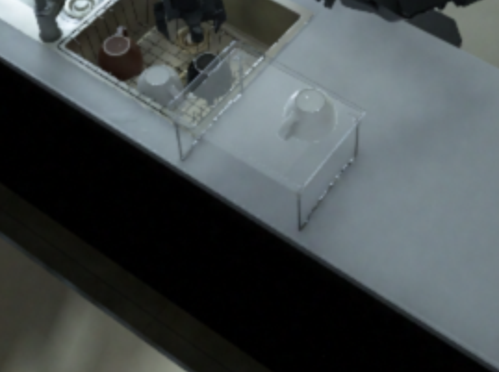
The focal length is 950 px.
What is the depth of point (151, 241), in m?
2.303
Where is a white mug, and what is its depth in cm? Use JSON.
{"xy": [305, 123], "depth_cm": 173.7}
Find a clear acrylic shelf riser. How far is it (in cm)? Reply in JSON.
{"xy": [229, 115], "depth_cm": 180.4}
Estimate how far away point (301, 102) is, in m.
1.747
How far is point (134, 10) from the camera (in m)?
2.209
